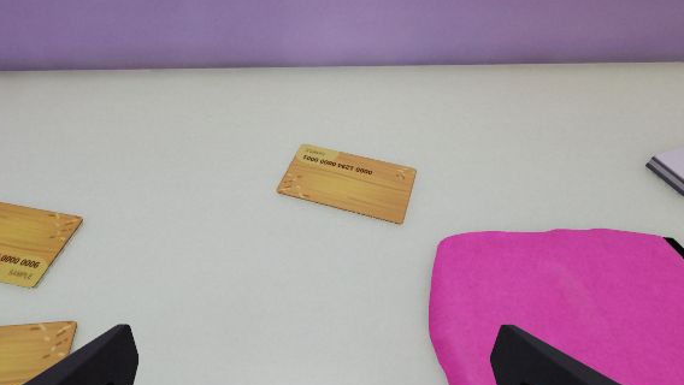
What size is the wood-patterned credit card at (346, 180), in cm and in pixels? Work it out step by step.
Actual size ~ 8.7 cm
Edges: (289, 166), (410, 197)
Size in the image = sqrt((410 - 289)**2 + (197 - 166)**2) = 125 px
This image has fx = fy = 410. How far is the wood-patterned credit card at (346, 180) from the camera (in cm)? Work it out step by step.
Depth = focal length * actual size / size in the image = 410 * 8.7 / 125 = 28.5 cm
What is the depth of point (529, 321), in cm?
20.6
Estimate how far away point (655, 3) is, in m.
0.327
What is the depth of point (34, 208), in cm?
26.6
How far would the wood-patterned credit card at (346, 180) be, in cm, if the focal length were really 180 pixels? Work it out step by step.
Depth = focal length * actual size / size in the image = 180 * 8.7 / 125 = 12.5 cm
